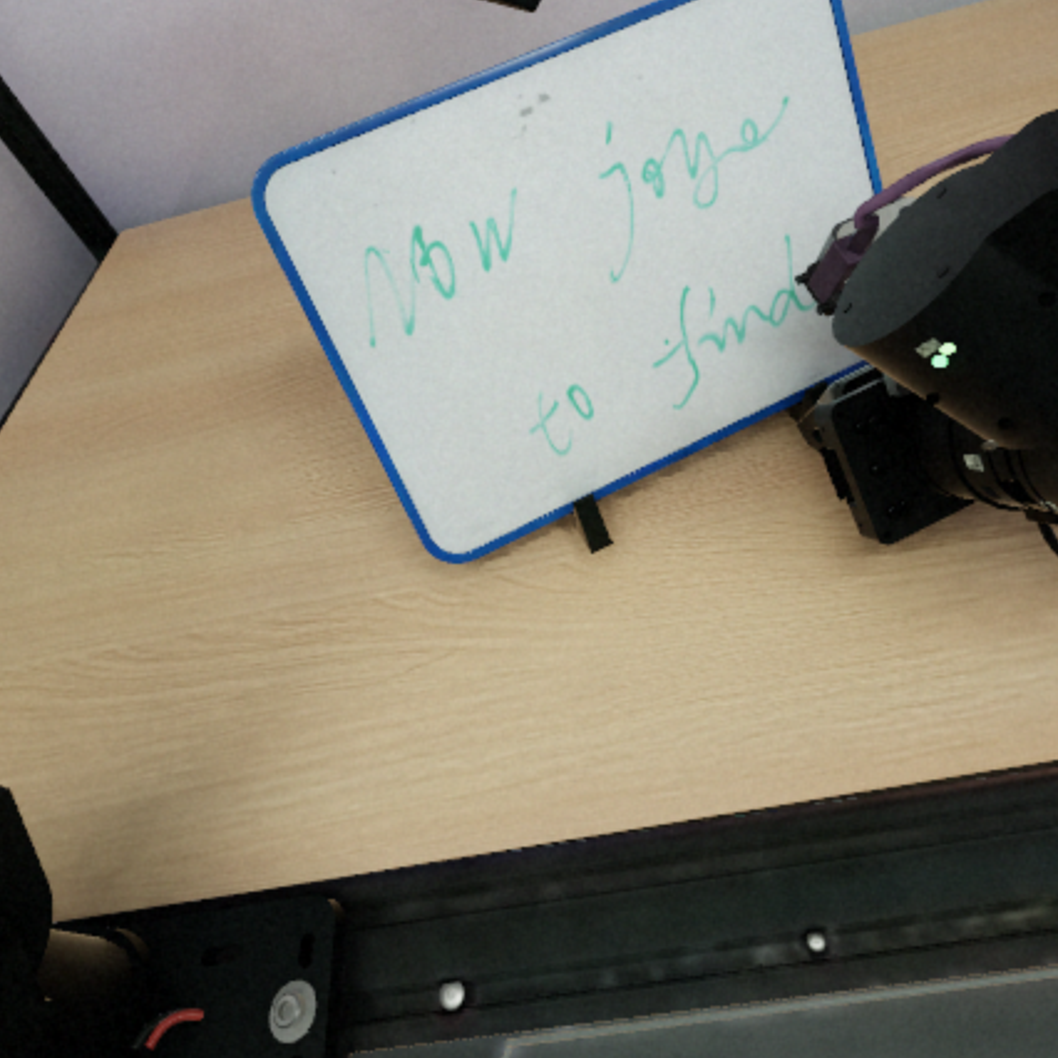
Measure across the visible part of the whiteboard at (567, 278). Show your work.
Actual size ≈ 30.0 cm
Edges: (335, 372), (876, 154)
Size in the image = √((876 - 335)² + (372 - 154)²) = 583 px
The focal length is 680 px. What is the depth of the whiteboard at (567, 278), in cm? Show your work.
Depth = focal length × actual size / size in the image = 680 × 30.0 / 583 = 35.0 cm
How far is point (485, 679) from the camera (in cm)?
33.4
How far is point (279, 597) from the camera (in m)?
0.40
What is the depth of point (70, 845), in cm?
32.6
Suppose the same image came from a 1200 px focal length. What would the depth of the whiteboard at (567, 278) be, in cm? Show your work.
Depth = focal length × actual size / size in the image = 1200 × 30.0 / 583 = 61.7 cm
